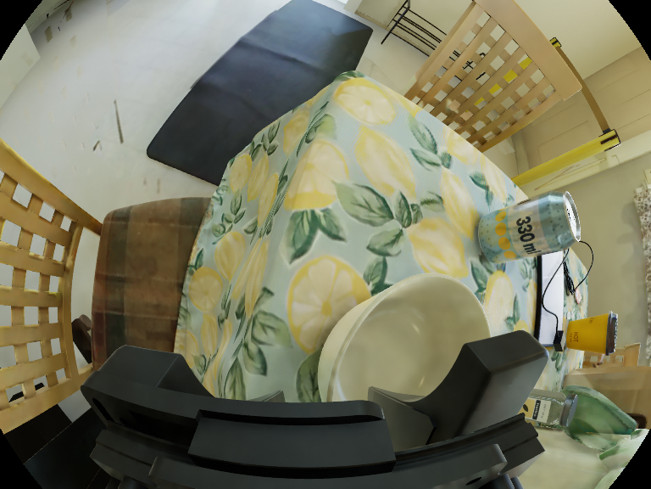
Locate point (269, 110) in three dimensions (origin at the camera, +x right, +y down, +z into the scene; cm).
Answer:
(-25.6, -60.7, 104.4)

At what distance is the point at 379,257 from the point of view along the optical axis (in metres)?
0.221

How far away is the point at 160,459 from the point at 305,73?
1.487m

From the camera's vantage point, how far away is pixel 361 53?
1377 mm

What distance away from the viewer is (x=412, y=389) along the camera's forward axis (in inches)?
7.84

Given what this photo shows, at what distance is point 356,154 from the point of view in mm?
235

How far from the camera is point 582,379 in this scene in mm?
311

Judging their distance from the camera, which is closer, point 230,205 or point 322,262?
point 322,262

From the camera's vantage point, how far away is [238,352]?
18.7 cm

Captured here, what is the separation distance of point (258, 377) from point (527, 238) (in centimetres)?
28.3

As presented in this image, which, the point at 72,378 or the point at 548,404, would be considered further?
the point at 72,378

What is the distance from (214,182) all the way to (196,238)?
21.62 inches

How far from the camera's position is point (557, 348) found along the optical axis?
312 mm

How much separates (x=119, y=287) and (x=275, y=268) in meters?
0.388

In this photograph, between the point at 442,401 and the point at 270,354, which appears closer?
the point at 442,401

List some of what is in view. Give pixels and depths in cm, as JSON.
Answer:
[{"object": "wooden chair", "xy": [150, 236], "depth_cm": 40.0}, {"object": "charging cable", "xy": [557, 340], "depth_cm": 31.2}, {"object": "soda can", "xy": [557, 227], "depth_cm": 17.8}, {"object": "yellow cup", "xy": [597, 335], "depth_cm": 29.1}]

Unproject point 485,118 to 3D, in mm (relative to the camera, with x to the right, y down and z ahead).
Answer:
(487, -383, 614)

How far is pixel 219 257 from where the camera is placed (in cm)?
40.4
